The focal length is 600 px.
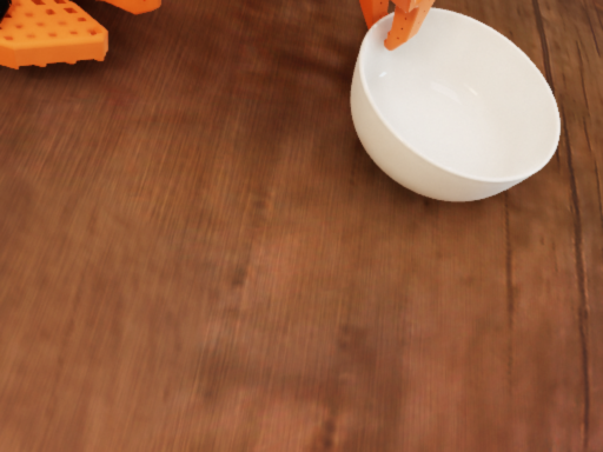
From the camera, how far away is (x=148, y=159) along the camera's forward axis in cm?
34.7

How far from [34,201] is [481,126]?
0.957 feet

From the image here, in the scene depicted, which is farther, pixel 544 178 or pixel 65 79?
pixel 544 178

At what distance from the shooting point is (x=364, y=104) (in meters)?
0.346

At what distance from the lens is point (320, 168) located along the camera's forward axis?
377 millimetres

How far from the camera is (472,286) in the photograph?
0.366m

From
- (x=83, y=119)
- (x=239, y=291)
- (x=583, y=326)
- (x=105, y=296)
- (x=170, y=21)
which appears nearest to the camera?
(x=105, y=296)

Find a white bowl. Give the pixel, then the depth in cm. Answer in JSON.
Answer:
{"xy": [489, 117], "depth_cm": 42.2}

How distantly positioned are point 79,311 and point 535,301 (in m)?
0.266

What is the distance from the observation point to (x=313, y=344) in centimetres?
32.1

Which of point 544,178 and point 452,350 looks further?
point 544,178

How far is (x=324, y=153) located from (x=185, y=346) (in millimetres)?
153

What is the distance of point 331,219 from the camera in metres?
0.361

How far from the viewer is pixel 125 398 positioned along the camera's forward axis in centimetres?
28.3

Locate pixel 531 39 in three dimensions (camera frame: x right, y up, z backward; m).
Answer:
(0.191, 0.155, -0.499)

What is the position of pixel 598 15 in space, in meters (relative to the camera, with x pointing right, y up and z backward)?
(0.269, 0.190, -0.543)

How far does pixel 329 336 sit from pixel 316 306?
1.8cm

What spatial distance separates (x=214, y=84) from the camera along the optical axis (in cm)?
38.6
